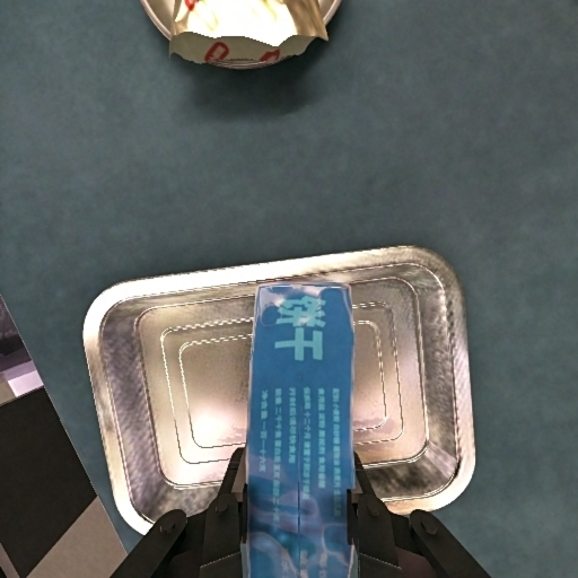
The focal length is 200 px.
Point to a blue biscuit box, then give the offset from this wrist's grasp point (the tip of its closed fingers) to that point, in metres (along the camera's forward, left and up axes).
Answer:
(285, 434), offset (-0.029, 0.005, 0.035)

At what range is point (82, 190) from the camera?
0.474 feet

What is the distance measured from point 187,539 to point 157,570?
0.01 metres

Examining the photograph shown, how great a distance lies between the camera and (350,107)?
14.1 cm

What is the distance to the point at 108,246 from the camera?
147 mm

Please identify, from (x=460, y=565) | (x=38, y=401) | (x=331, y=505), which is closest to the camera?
(x=460, y=565)

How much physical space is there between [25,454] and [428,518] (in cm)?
33.8

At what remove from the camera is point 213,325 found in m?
0.15

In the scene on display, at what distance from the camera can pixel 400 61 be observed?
139mm

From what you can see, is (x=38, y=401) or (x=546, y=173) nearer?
(x=546, y=173)

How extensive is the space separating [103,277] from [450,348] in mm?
248

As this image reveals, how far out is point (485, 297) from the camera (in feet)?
0.49

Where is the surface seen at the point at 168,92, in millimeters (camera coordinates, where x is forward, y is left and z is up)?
(140, 84, 138)

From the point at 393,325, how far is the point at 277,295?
0.338ft

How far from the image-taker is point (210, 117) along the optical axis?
141 mm

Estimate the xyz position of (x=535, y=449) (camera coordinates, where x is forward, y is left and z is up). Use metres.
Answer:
(0.156, -0.192, -0.125)

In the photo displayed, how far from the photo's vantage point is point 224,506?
8.0cm

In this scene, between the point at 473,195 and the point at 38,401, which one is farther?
the point at 38,401
